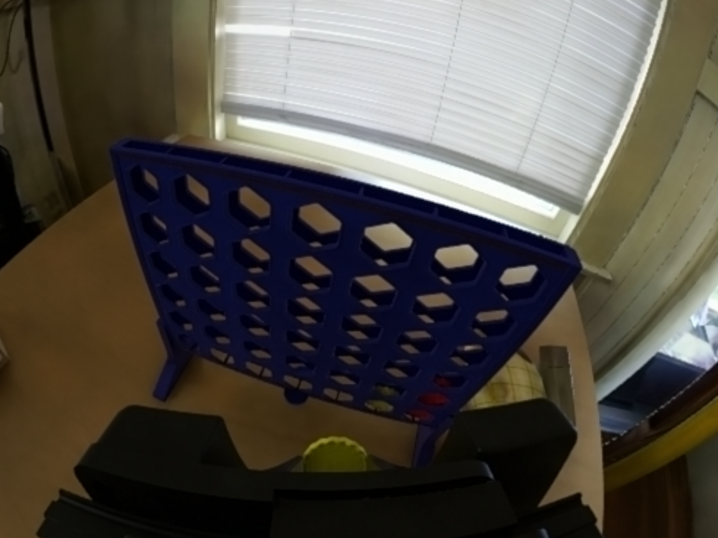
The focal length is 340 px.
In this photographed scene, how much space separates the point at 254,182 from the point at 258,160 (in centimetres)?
1.5

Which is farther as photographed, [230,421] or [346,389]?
[230,421]

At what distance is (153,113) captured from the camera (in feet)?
2.450

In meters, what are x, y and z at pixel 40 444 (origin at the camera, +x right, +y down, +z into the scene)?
(-0.311, 0.182, 0.193)

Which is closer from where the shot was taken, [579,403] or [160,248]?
[160,248]

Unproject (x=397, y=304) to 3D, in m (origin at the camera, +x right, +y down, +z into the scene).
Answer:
(0.021, 0.018, 0.176)

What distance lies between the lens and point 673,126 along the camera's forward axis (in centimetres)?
42.6

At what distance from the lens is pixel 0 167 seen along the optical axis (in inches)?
16.90

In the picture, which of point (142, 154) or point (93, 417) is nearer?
point (142, 154)

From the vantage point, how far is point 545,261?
139 mm

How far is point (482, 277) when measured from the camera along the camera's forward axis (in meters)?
0.154

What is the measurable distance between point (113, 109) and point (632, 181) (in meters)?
1.387

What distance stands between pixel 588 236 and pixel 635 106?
30.8cm

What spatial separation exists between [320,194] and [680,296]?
1064 mm

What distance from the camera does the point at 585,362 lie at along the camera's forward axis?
16.28 inches

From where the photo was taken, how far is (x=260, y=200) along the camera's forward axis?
1.804ft

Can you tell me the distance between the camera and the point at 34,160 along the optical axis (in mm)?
761
